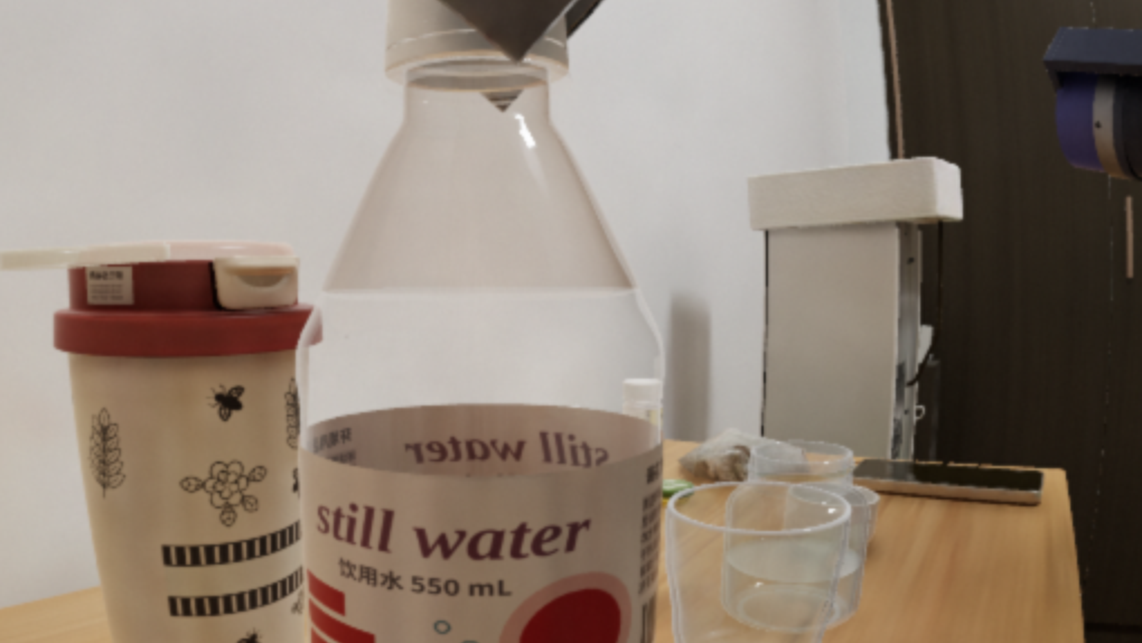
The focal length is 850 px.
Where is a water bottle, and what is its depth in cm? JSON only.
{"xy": [471, 323], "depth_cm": 11.4}
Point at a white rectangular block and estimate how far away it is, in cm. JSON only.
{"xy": [905, 184], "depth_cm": 81.3}
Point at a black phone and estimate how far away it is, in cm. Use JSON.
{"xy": [970, 482], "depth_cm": 55.5}
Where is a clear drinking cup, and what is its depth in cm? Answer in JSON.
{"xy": [780, 592], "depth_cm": 28.7}
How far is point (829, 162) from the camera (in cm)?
175.0
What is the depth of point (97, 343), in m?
0.221
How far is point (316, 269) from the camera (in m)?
0.577
